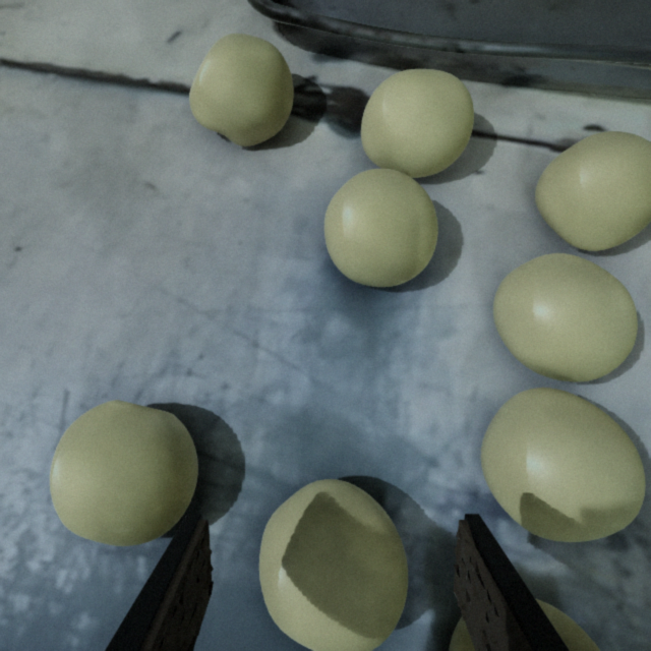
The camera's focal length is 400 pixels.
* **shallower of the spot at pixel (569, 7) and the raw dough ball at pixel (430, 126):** The raw dough ball at pixel (430, 126).
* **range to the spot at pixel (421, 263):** 7.6 inches.
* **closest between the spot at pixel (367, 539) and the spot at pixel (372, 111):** The spot at pixel (367, 539).
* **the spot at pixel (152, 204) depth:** 9.0 inches.
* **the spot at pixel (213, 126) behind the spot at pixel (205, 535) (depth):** 4.5 inches.
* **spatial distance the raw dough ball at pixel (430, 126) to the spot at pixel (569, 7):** 6.3 inches.
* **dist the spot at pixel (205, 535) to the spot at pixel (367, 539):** 2.5 inches.
